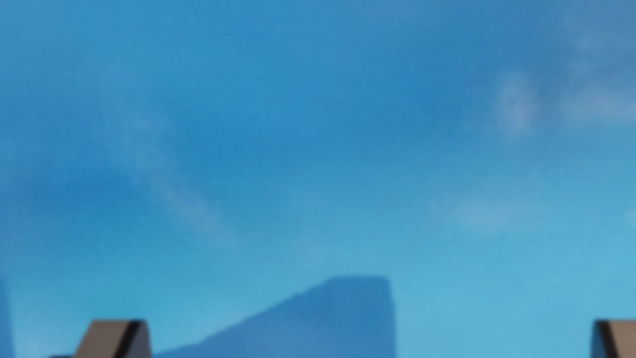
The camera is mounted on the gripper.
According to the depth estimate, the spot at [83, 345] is 17.9 centimetres from the camera.
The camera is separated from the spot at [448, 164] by 23.2 centimetres.
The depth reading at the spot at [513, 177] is 23.2 centimetres.
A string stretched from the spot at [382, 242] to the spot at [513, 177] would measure 2.5 centimetres.
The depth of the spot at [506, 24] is 22.2 centimetres.
